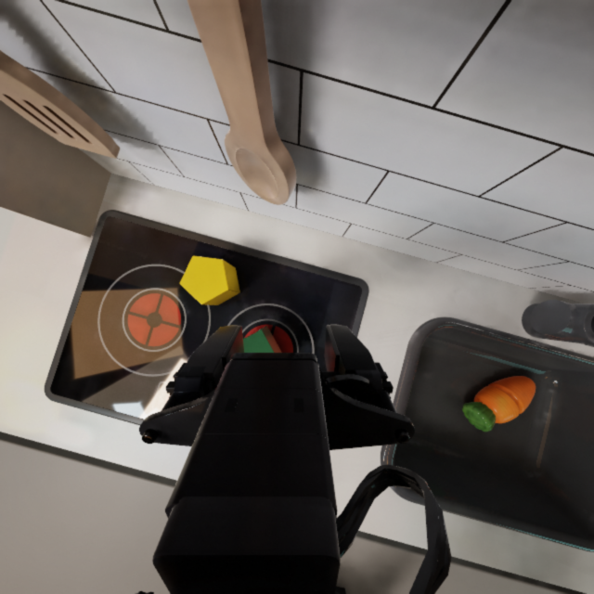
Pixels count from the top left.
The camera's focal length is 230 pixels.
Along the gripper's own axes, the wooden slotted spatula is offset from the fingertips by 11.5 cm to the left, 11.9 cm up and 1.7 cm forward.
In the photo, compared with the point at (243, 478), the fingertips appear higher.
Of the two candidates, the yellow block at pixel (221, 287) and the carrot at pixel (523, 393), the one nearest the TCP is the yellow block.
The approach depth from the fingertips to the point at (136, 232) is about 10.7 cm.
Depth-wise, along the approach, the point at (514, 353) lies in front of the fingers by 8.6 cm.
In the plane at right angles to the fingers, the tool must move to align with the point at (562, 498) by 29.8 cm to the right and 22.1 cm down.
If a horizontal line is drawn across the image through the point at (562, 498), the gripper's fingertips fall above it.
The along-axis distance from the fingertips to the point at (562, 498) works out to 1.7 cm.
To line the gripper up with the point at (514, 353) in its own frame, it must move 7.9 cm down.
